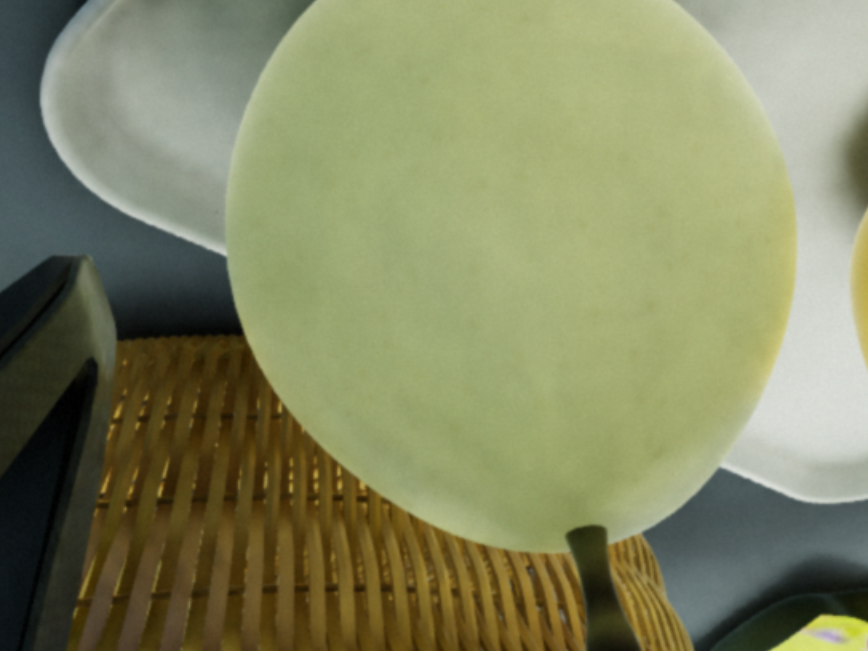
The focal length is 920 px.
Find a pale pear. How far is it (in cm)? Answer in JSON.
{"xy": [464, 151], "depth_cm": 8.6}
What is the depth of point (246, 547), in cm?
17.9
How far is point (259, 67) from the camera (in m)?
0.149
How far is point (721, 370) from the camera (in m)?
0.088
